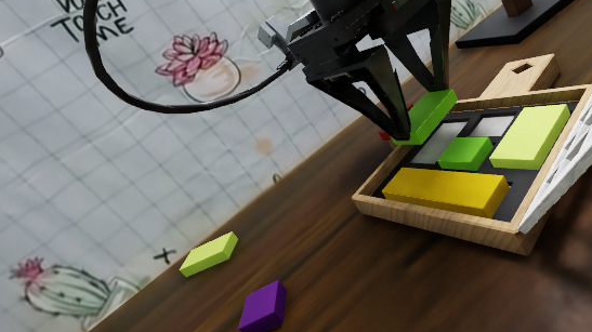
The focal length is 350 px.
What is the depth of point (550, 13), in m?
0.384
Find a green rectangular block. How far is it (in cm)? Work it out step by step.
Pixel: (419, 114)
Opposite edges: (401, 144), (446, 89)
Apparent size = sqrt((446 - 401)**2 + (144 - 89)**2) = 71 px
Actual size ~ 5.8 cm
Depth = focal length * actual size / apparent size = 350 * 5.8 / 71 = 28.6 cm
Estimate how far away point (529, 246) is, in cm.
16.8
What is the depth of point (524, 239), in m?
0.166
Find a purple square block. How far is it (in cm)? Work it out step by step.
Pixel: (264, 307)
Opposite edges: (240, 321), (285, 299)
Apparent size = sqrt((285 - 240)**2 + (321 - 299)**2) = 50 px
Actual size ~ 3.1 cm
Depth = focal length * actual size / apparent size = 350 * 3.1 / 50 = 21.7 cm
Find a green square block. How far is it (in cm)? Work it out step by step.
Pixel: (465, 155)
Opposite edges: (441, 154), (488, 153)
Apparent size = sqrt((488 - 441)**2 + (154 - 153)**2) = 47 px
Actual size ~ 3.1 cm
Depth = focal length * actual size / apparent size = 350 * 3.1 / 47 = 23.1 cm
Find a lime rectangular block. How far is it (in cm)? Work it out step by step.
Pixel: (206, 253)
Opposite edges: (179, 268), (236, 242)
Apparent size = sqrt((236 - 179)**2 + (268 - 242)**2) = 63 px
Actual size ~ 6.1 cm
Depth = focal length * actual size / apparent size = 350 * 6.1 / 63 = 33.9 cm
